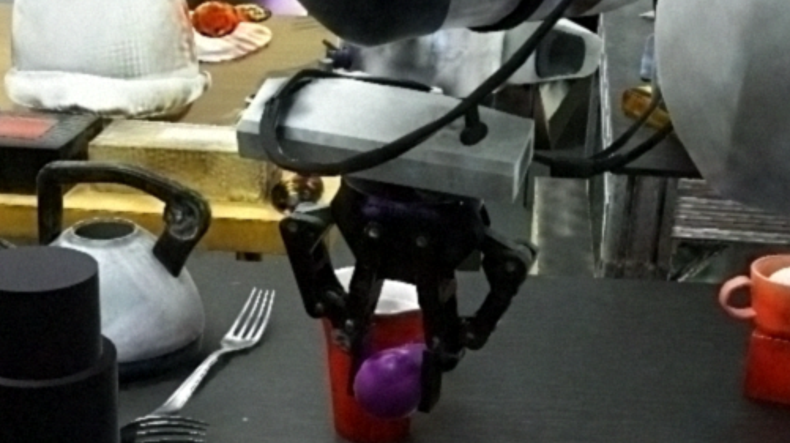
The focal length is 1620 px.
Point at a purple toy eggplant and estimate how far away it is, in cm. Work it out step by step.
Location: (395, 377)
Opposite edges: (385, 420), (390, 348)
Size in pixels = sqrt((390 - 385)**2 + (420 - 348)**2) = 72 px
True size ~ 3.9 cm
Depth = focal length * true size / size in pixels = 1620 * 3.9 / 72 = 87.8 cm
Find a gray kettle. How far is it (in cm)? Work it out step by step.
Location: (150, 323)
Opposite edges: (124, 162), (124, 382)
Size in pixels = 382 - 162 = 220 px
True size ~ 15.1 cm
Depth = focal length * true size / size in pixels = 1620 * 15.1 / 220 = 111.2 cm
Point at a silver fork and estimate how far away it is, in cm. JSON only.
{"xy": [182, 399], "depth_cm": 110.2}
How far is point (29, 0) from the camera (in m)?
1.501
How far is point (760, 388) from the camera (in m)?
1.088
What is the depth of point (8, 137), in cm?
142.7
